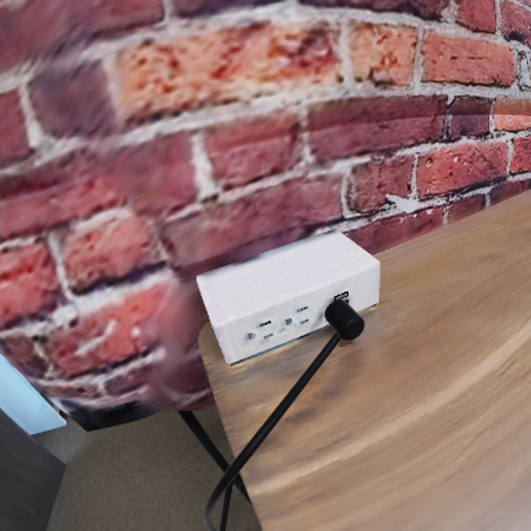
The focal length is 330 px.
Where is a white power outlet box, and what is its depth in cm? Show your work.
Location: (245, 329)
Edge pixels: (210, 322), (380, 261)
Apparent size = √((380 − 210)² + (322 − 261)²) = 181 px
Physical size ≈ 13.7 cm
Depth = focal length × physical size / apparent size = 330 × 13.7 / 181 = 25.0 cm
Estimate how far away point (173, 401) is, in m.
0.349
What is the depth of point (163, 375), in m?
0.325
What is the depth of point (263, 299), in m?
0.236
